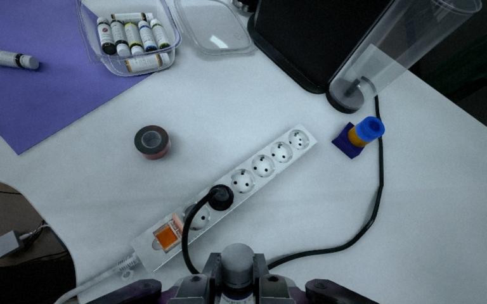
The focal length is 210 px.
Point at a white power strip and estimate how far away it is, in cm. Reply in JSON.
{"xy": [157, 251], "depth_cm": 27.0}
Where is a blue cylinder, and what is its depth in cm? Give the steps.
Position in the image: (370, 124)
Edges: (359, 137), (381, 121)
Apparent size = √((381 − 359)² + (137 − 121)²) = 27 px
Physical size ≈ 4.6 cm
Depth = focal length × physical size ÷ apparent size = 210 × 4.6 ÷ 27 = 35.8 cm
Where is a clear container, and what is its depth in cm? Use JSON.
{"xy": [399, 28], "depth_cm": 29.8}
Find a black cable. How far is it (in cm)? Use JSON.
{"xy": [382, 167], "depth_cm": 41.8}
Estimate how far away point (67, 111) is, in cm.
36.0
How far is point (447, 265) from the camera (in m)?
0.37
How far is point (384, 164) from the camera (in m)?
0.43
